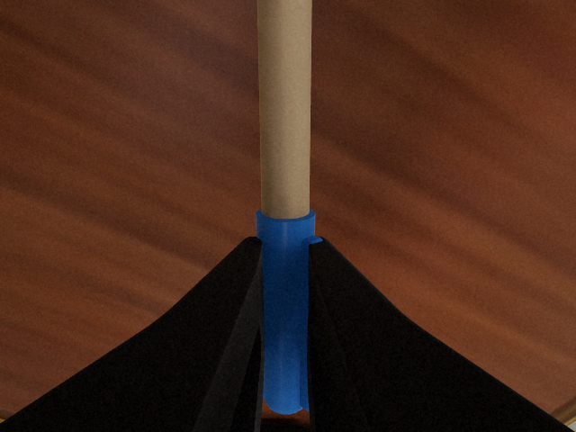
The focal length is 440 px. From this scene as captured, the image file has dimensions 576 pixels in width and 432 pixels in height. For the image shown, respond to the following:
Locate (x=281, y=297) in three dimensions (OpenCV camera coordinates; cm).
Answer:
(-0.1, 1.3, 7.2)

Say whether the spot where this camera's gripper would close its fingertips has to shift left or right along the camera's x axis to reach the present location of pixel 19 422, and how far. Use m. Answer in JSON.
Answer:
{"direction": "left", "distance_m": 0.016}

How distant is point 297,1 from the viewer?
6.0cm

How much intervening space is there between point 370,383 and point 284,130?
0.137ft

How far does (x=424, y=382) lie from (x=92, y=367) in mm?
24

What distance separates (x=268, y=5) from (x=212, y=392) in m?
0.050

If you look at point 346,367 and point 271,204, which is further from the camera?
point 271,204

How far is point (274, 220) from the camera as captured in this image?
0.068 meters

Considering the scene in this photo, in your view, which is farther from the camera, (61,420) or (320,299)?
(320,299)

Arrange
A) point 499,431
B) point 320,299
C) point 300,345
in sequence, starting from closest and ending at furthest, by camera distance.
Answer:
point 499,431
point 320,299
point 300,345

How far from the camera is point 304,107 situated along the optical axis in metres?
0.065

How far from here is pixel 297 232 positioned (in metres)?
0.068

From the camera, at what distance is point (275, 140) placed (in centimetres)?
6.5

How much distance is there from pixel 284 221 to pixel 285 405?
34mm

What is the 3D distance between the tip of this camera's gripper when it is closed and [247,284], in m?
0.028

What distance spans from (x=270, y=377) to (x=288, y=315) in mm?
13

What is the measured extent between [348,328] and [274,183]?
3.2 centimetres

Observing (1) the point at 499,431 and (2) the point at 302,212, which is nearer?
(1) the point at 499,431

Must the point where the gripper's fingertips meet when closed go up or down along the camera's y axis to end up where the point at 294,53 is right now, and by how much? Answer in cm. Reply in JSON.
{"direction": "up", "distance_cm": 3.1}

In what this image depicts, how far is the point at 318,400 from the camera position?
6.2 cm

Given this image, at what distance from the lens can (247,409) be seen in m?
0.061

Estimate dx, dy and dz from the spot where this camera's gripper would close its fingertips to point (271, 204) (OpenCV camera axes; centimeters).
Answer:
(-0.2, -1.1, -1.0)

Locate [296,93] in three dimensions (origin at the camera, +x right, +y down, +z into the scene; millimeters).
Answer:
(1, -17, 63)

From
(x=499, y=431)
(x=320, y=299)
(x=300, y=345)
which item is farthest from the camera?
(x=300, y=345)

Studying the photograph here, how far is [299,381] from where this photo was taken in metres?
0.077

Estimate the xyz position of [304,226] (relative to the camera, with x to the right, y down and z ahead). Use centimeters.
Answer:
(0.3, 0.2, 6.9)

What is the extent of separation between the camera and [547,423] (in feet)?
0.087
